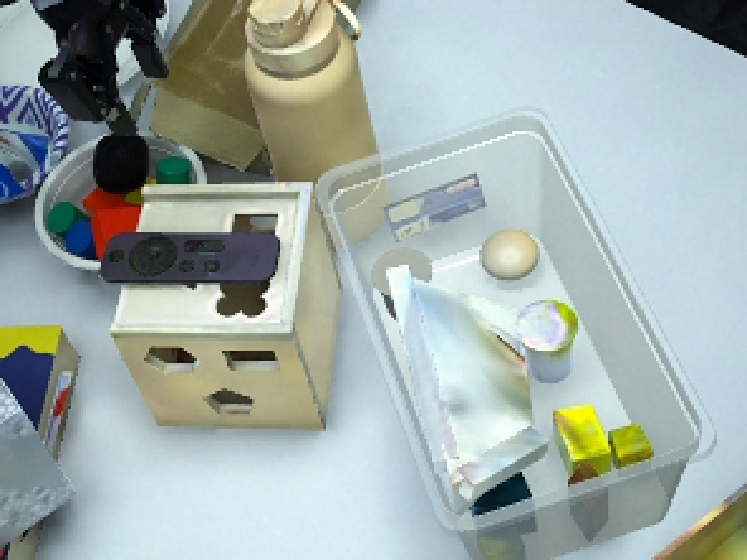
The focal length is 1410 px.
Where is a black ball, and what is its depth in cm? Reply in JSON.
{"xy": [124, 157], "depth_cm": 123.2}
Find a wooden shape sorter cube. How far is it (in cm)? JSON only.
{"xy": [253, 374], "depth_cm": 106.7}
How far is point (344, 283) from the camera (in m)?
1.207
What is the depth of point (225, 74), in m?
1.289
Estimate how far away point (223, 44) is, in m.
1.308
